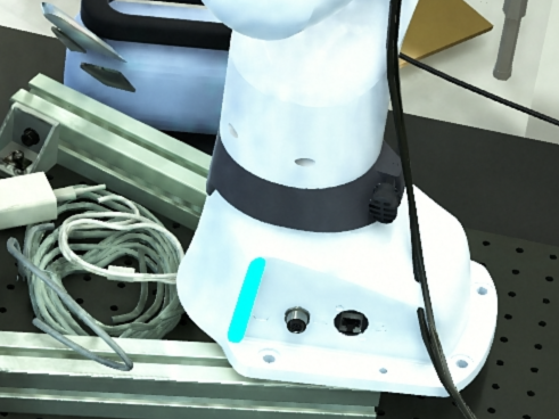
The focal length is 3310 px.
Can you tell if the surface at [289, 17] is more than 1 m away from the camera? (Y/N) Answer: Y
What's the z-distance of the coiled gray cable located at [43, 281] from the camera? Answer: roughly 2.23 m
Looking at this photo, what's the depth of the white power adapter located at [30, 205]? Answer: roughly 2.39 m
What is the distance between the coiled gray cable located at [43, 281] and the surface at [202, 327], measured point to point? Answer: roughly 0.12 m
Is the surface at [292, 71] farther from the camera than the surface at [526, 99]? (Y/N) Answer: N
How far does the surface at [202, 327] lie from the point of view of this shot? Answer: roughly 2.27 m
